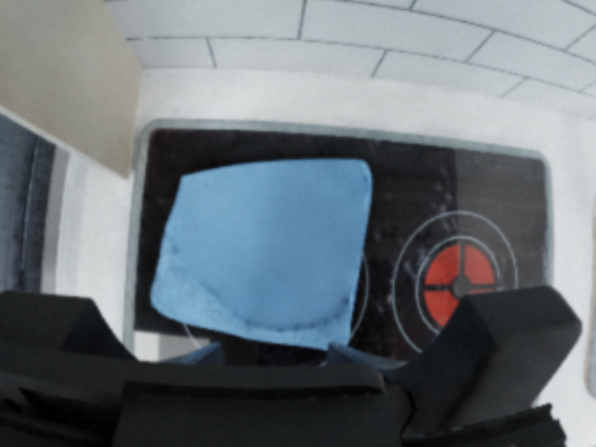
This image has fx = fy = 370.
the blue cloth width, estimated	4.2 inches.
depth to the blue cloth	7.6 inches.
